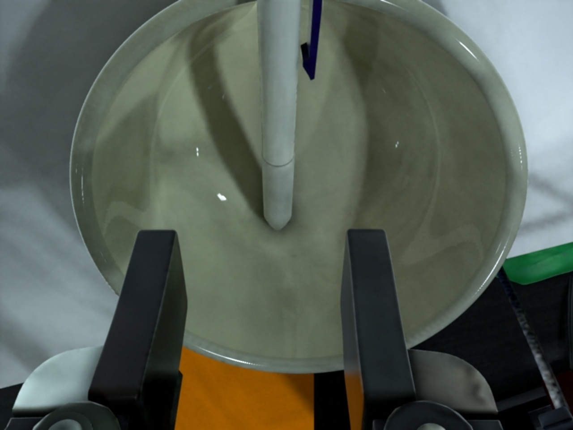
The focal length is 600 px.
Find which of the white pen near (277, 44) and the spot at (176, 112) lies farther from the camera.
spot at (176, 112)
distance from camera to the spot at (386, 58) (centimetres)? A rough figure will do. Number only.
20
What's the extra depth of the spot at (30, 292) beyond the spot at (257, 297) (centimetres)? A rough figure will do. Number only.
5
